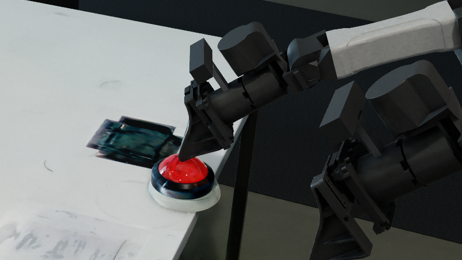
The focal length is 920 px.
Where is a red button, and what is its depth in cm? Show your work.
Pixel: (198, 194)
Endpoints: (150, 178), (219, 189)
Span in pixels = sqrt((219 - 150)**2 + (189 - 178)**2) = 70 px
Physical span ~ 11.4 cm
Distance from the camera = focal length * physical span / span in pixels = 920 * 11.4 / 70 = 149.8 cm
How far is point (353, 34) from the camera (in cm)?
133.2
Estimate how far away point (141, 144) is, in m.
1.619
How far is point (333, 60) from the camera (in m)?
1.327
